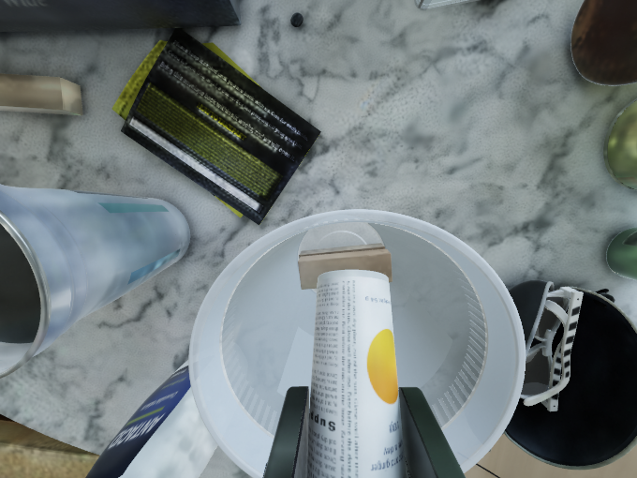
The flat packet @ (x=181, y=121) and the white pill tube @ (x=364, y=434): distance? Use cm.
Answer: 23.9 centimetres
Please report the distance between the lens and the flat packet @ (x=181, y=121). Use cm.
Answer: 19.2 centimetres
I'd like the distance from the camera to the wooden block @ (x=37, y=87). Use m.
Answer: 0.186 metres
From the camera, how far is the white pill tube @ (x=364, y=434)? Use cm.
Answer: 6.0 centimetres
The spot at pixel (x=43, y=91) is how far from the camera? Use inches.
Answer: 7.3 inches
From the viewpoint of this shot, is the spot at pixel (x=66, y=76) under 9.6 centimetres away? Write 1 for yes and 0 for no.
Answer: 0
